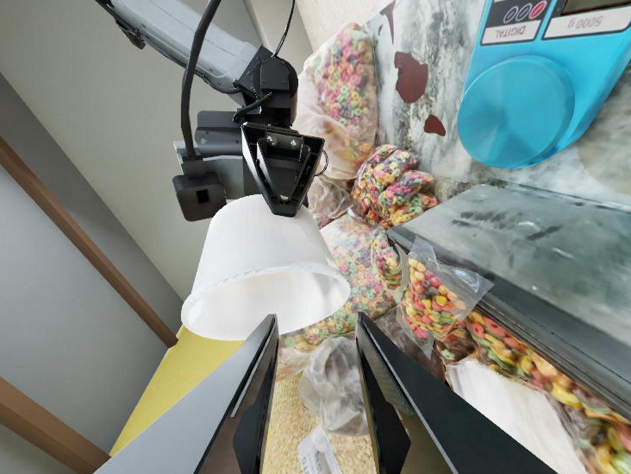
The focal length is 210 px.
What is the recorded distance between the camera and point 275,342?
9.2 centimetres

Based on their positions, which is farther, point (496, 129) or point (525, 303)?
point (496, 129)

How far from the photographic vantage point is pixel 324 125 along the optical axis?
0.529m

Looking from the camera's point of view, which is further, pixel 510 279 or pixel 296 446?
pixel 296 446

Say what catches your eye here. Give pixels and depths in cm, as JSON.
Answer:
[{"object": "sealed cereal bag", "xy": [385, 260], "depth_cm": 32.6}, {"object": "white plastic tub", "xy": [237, 282], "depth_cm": 19.0}]

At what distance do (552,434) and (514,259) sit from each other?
0.160 meters

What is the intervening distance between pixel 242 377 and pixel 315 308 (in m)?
0.124

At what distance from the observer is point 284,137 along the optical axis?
6.65 inches

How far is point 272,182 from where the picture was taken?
0.487 ft

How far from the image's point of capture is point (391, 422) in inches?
3.23

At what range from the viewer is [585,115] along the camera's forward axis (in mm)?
224

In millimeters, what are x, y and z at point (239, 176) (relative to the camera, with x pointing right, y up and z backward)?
(-83, 67, -228)

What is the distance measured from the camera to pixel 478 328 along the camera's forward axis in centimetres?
25.1

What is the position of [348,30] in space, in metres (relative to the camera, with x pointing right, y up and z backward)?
(0.071, 0.447, -0.456)

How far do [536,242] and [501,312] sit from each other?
113 millimetres

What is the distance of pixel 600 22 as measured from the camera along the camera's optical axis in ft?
0.633

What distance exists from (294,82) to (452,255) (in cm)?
29.3

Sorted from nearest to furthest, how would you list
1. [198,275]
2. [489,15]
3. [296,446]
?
1. [198,275]
2. [489,15]
3. [296,446]
